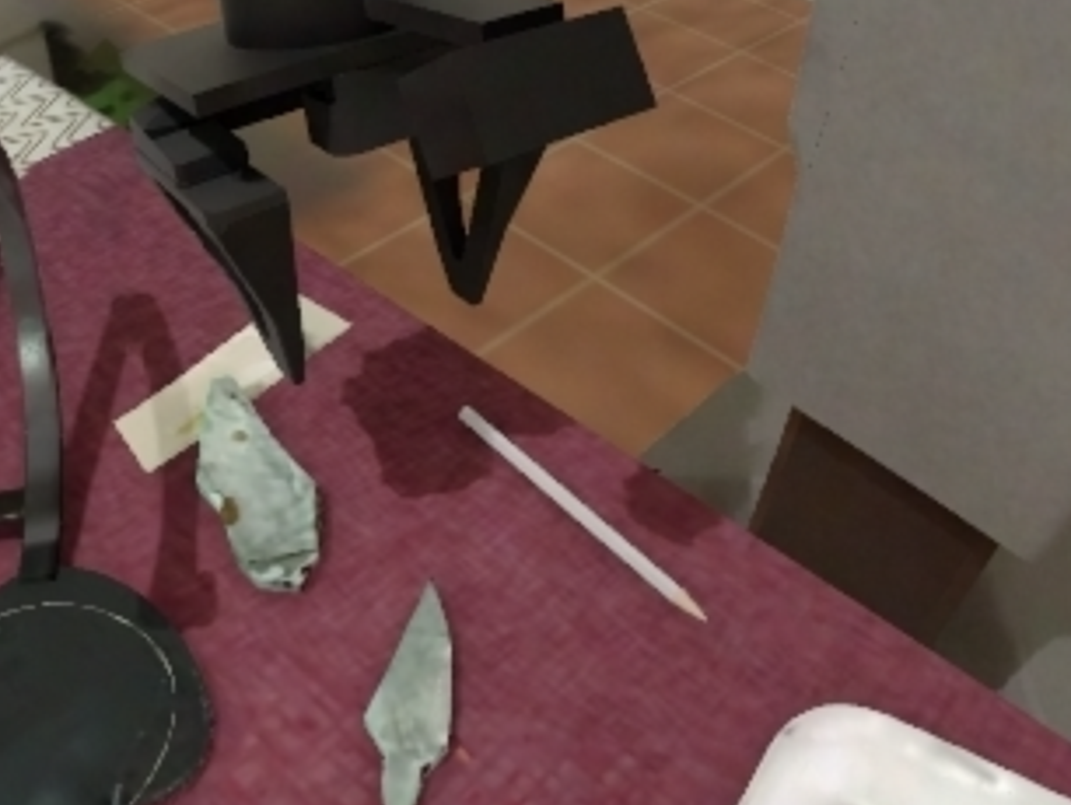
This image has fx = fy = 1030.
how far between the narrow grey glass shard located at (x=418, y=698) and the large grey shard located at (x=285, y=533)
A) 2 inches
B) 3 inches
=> B)
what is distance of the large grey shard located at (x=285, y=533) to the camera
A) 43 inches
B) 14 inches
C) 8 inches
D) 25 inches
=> B)
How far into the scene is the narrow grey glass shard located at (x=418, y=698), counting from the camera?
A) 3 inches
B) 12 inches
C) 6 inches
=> B)
